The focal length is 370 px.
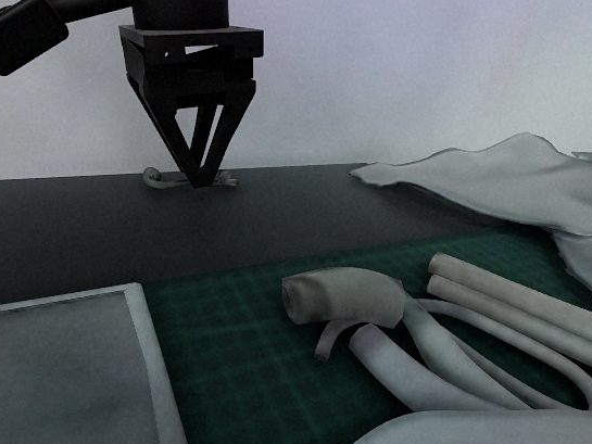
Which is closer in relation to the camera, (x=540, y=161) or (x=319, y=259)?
(x=319, y=259)

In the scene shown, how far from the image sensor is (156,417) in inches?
4.40

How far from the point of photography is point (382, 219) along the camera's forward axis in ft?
0.935

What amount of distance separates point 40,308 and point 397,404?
141 millimetres

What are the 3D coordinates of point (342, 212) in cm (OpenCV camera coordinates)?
(3.4, -0.8, 28.5)

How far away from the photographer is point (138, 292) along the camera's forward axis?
6.14 inches

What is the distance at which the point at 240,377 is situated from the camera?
135mm

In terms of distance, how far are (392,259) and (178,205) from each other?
0.143 meters

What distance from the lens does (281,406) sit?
12.9cm

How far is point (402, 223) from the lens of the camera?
0.285 metres

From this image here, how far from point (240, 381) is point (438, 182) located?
0.823 feet

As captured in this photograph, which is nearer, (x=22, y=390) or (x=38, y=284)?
(x=22, y=390)

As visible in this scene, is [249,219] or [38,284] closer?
[38,284]

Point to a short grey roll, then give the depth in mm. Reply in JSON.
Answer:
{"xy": [376, 291], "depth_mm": 160}

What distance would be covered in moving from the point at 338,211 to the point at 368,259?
6.9cm

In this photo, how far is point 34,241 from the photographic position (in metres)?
0.186

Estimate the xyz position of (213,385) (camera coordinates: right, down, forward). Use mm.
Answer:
(-29, 57, 130)

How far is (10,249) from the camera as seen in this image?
176 millimetres
